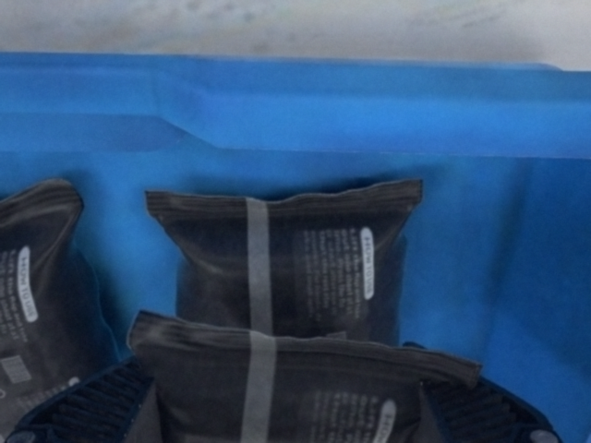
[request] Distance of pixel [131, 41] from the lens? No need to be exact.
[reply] 17 centimeters
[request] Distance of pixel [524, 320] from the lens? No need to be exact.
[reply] 21 centimeters
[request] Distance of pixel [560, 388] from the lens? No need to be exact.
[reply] 19 centimeters
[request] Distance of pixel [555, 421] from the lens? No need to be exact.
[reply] 20 centimeters
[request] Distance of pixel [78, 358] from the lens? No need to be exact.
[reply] 21 centimeters
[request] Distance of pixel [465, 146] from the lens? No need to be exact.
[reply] 10 centimeters
